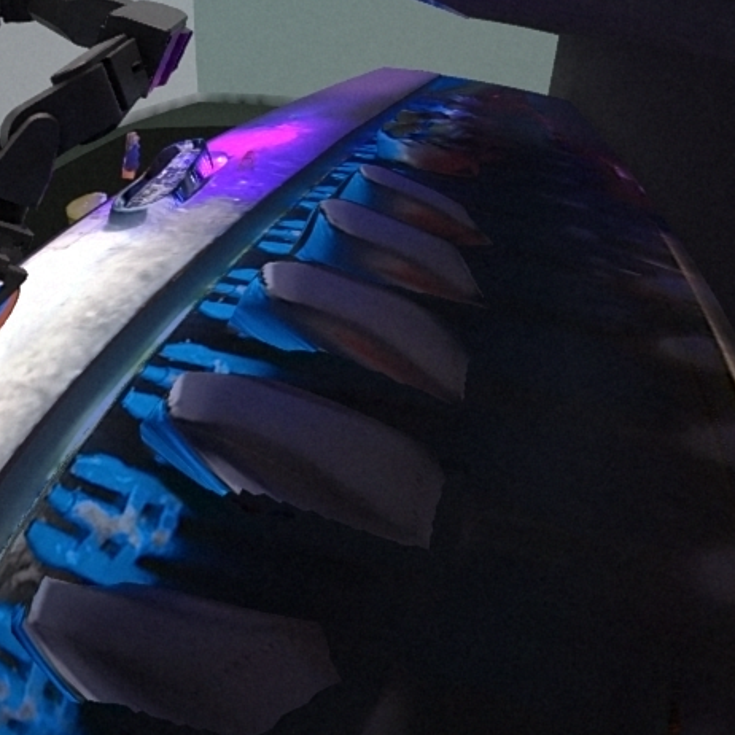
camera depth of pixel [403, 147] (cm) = 80.3
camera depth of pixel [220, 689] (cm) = 16.9
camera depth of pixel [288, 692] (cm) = 19.2
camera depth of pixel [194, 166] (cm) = 62.3
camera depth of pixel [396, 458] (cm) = 29.6
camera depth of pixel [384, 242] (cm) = 47.7
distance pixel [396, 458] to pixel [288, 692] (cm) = 15.5
